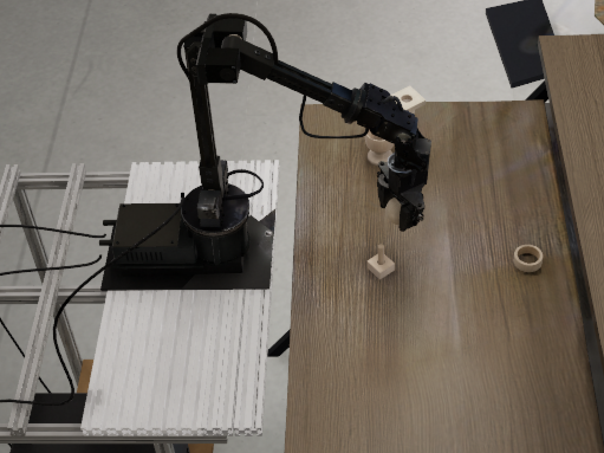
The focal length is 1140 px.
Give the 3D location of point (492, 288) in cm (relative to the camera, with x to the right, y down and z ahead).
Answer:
(27.0, 8.7, 161.7)

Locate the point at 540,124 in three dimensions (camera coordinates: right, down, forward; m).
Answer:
(0.387, -0.165, 1.838)

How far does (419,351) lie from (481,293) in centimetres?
13.6

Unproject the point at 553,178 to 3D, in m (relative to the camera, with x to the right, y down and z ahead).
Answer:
(0.389, -0.075, 1.756)

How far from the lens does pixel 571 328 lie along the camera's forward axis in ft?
5.125

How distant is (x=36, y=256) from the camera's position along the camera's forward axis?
199.3 centimetres

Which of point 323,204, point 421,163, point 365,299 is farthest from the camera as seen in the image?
point 323,204

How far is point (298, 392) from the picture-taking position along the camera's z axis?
4.974 ft

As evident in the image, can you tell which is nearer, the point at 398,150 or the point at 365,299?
the point at 398,150

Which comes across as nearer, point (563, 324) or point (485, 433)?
point (485, 433)

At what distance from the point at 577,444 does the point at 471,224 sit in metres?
0.392

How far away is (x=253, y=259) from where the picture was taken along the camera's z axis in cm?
167.9

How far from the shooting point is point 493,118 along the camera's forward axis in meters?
1.853

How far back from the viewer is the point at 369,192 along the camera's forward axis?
1757 millimetres

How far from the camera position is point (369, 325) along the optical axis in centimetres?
158.4

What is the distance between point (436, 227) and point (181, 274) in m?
0.386

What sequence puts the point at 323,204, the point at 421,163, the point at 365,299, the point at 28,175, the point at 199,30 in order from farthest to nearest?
1. the point at 28,175
2. the point at 323,204
3. the point at 365,299
4. the point at 421,163
5. the point at 199,30

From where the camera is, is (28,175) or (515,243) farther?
(28,175)

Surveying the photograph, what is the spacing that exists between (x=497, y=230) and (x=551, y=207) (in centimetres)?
9.6

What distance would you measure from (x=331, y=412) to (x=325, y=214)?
353mm

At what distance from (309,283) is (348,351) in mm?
134

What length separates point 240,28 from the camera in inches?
55.70

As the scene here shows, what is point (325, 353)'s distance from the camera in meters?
1.556
